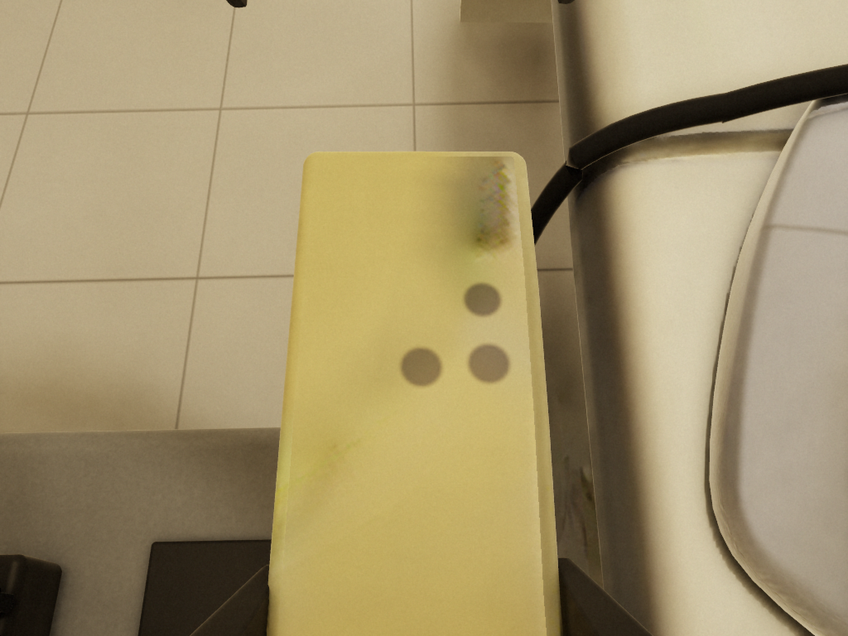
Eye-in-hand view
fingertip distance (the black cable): 12.3 centimeters
